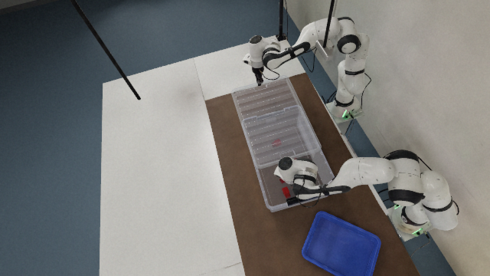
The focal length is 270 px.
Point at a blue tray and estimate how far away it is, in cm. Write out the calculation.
Location: (348, 250)
Edges: (331, 273), (353, 224)
Apparent size = √((353 − 331)² + (273 − 224)²) = 54 px
True size ≈ 27.0 cm
Distance = focal length × true size / apparent size = 270 × 27.0 / 54 = 135.0 cm
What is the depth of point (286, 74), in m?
2.038
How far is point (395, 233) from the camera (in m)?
1.374
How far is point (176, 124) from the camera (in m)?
1.894
